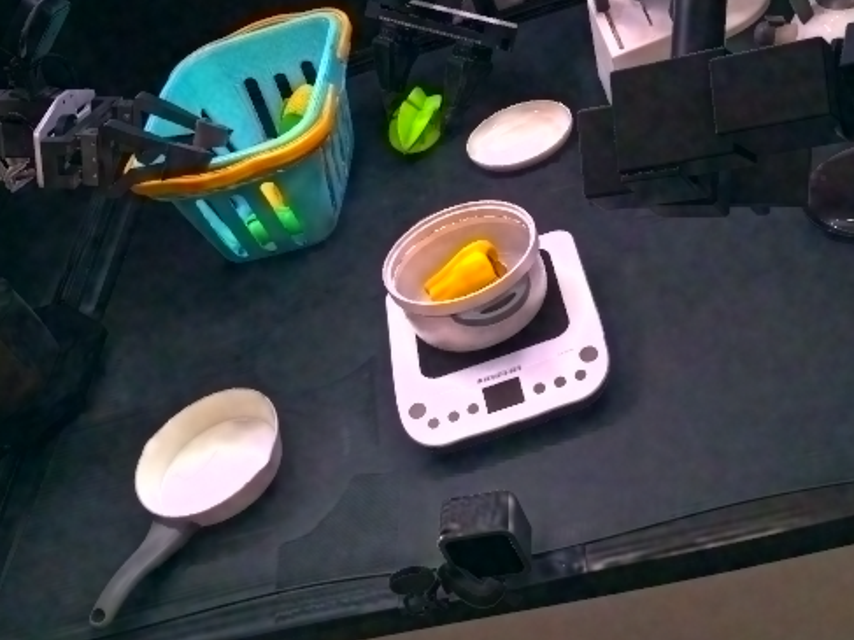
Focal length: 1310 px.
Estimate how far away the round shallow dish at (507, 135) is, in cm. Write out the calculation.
Physical size ≈ 10.2 cm
Edges: (471, 160), (569, 111)
Size in the image = √((569 - 471)² + (160 - 111)²) = 110 px
Distance = focal length · physical size / size in the image = 1310 · 10.2 / 110 = 121.5 cm
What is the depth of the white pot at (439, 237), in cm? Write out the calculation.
Physical size ≈ 10.7 cm
Edges: (394, 302), (539, 254)
Size in the image = √((539 - 394)² + (302 - 254)²) = 153 px
Distance = focal length · physical size / size in the image = 1310 · 10.7 / 153 = 91.6 cm
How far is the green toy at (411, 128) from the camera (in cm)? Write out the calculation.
Physical size ≈ 4.3 cm
Edges: (389, 128), (434, 128)
Size in the image = 434 - 389 = 45 px
Distance = focal length · physical size / size in the image = 1310 · 4.3 / 45 = 125.2 cm
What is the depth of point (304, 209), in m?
1.15
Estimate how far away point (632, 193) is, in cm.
53.2
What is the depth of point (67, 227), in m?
1.39
